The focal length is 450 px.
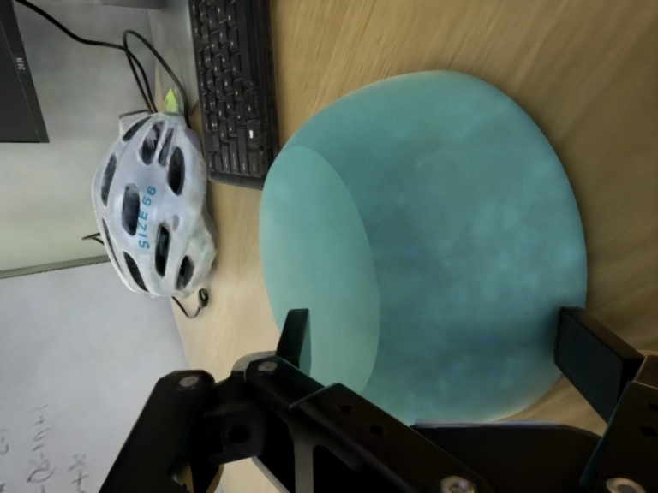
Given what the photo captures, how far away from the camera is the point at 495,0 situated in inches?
6.78

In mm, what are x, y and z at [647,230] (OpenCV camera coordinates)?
(98, -5, 139)

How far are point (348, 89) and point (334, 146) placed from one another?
0.376 ft

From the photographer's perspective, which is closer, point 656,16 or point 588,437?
point 588,437

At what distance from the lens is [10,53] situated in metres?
0.472

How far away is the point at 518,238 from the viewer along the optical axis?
0.484 feet

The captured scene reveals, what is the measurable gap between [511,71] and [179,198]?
1.429 feet

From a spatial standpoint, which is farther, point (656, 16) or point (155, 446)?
point (656, 16)

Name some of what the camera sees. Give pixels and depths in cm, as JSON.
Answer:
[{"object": "white bike helmet", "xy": [147, 187], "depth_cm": 52.3}, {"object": "black cable", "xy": [152, 50], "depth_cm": 53.5}]

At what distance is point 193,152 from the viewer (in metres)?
0.551

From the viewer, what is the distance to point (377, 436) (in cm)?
8.1

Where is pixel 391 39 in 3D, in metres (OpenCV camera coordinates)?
(0.032, -0.104, 0.227)

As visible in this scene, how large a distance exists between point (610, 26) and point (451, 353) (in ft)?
0.374

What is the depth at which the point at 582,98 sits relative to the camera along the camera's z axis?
0.491 feet

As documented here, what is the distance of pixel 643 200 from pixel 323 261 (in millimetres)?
110

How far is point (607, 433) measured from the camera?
8.1cm

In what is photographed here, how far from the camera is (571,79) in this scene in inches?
5.98
